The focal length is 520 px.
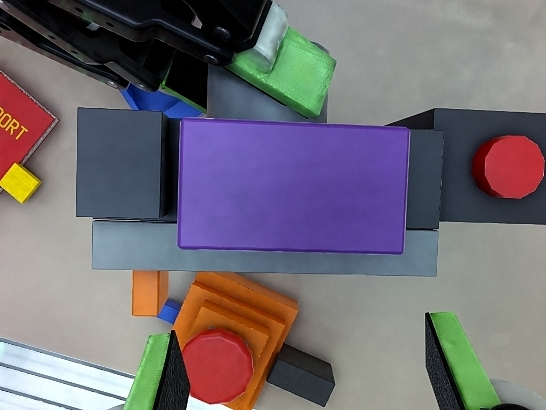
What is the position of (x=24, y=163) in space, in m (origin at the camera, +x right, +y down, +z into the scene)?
(-0.219, -0.037, 0.457)

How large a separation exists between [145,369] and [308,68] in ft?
0.354

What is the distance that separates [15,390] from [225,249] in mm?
641

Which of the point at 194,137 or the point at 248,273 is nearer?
the point at 194,137

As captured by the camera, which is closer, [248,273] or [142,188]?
[142,188]

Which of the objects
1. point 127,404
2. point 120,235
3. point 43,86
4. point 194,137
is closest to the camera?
point 194,137

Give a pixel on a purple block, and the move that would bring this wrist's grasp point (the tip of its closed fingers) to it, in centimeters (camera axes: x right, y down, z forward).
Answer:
(295,192), offset (-0.5, -4.2, -5.9)

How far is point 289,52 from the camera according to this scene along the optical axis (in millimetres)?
171

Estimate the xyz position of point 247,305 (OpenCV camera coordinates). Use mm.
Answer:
(-21, 84, 433)

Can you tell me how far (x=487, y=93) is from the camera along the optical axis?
445 millimetres

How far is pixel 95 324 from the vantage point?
47.3cm

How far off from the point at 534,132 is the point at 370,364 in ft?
1.121

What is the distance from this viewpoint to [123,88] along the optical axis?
219 mm

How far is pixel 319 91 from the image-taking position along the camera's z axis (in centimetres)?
17.9

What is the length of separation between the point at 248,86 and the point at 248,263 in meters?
0.062

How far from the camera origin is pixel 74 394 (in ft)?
2.053

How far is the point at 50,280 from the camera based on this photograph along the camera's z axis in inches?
18.49

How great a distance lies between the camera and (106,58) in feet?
0.608
